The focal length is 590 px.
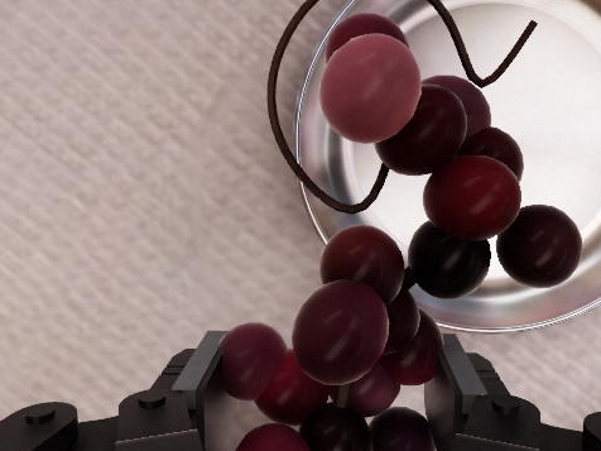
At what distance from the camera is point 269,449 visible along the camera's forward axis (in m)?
0.12

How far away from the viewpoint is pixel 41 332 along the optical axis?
0.27 m

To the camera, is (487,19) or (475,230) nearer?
(475,230)

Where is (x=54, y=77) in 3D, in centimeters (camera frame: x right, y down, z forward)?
(-9.9, -6.0, 24.3)

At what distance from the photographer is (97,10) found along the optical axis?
235 mm

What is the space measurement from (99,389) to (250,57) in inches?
6.21

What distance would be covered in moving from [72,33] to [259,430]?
18.1 cm

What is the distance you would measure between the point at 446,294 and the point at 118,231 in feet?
0.54

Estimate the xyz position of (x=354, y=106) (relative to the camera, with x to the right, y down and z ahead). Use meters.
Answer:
(0.009, -0.020, 0.100)

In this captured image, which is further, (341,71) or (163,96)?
(163,96)

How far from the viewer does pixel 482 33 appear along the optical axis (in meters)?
0.21

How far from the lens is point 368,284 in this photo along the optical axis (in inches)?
4.62

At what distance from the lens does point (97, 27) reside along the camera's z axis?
23.6 centimetres

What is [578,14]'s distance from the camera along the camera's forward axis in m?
0.20

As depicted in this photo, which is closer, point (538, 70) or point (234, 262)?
point (538, 70)

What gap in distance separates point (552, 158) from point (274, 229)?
0.11m

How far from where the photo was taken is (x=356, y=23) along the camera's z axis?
4.75 inches
